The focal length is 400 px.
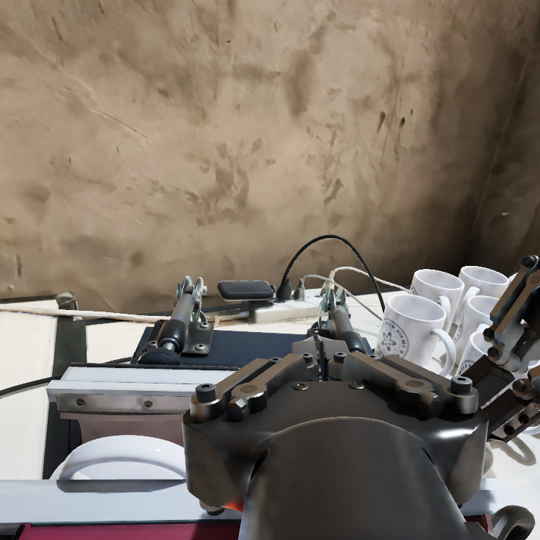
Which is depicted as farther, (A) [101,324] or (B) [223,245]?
(B) [223,245]

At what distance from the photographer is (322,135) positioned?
0.812 m

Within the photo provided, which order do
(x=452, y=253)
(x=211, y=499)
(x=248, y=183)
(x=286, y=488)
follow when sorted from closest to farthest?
(x=286, y=488), (x=211, y=499), (x=248, y=183), (x=452, y=253)

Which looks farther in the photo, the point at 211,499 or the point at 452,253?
the point at 452,253

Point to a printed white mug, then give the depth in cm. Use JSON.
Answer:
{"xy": [407, 321], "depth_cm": 52.5}

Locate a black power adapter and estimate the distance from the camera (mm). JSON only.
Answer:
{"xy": [245, 294], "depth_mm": 646}

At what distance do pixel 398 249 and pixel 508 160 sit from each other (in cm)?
34.7

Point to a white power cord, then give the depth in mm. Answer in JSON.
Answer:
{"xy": [143, 318], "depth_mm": 636}

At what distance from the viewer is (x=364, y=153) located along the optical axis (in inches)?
34.14

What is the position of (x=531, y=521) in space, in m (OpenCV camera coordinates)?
(0.074, 0.071, 0.101)

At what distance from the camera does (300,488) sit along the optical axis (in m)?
0.069

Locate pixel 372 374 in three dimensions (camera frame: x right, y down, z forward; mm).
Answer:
(36, 37, 135)

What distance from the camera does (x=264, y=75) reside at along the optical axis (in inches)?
28.59

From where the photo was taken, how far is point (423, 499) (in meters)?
0.064

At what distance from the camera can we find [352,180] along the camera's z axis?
0.880 m

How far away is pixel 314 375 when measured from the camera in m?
0.159

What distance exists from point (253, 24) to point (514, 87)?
67.1cm

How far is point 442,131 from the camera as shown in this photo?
0.930 meters

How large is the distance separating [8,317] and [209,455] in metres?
0.636

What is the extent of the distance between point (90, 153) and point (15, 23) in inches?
6.74
